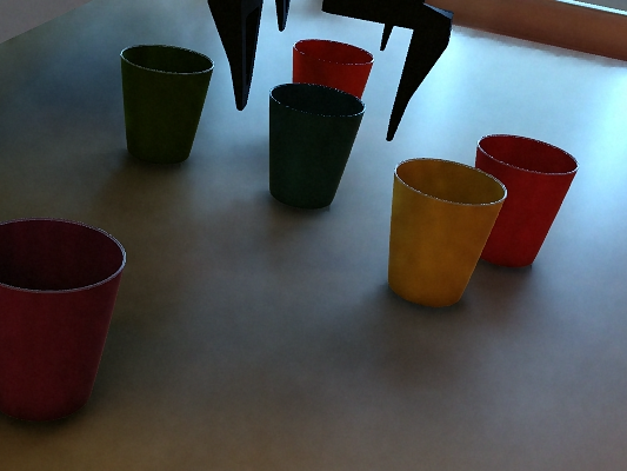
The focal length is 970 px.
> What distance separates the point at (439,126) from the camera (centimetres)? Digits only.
104
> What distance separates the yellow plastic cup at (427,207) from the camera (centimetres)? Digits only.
63
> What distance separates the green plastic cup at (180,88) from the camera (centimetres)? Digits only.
78
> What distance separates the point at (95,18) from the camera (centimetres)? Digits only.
120
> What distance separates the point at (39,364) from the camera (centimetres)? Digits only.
47
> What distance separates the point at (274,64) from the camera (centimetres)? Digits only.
115
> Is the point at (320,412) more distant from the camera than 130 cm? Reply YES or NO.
NO.
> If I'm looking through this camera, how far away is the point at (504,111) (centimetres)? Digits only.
113
